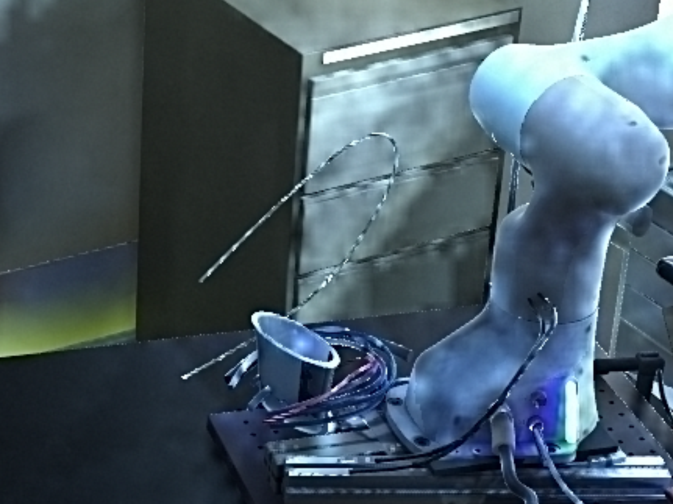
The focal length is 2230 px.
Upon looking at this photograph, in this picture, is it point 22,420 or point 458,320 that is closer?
point 22,420

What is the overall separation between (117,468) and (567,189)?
56.1 centimetres

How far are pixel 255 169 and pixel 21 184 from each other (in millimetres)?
483

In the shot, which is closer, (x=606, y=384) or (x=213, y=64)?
(x=606, y=384)

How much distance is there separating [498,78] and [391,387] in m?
0.369

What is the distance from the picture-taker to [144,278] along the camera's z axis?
3.955m

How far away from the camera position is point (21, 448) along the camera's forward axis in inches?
92.28

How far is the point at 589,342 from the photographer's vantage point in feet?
7.514

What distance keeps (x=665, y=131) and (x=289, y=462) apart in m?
1.412

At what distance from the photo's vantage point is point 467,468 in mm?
2260

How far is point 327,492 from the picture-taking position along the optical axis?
2.248 meters

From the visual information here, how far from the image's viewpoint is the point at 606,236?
7.282ft

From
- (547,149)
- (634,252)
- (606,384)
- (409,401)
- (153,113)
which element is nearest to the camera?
(547,149)

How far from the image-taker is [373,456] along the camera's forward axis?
7.447 ft

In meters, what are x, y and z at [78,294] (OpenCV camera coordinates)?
(-0.458, 0.075, 3.967)

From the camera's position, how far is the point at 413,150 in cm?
356.2

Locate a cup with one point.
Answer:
(280, 342)

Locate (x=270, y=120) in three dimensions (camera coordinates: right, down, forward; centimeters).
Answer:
(-10.2, -20.4, 347.4)
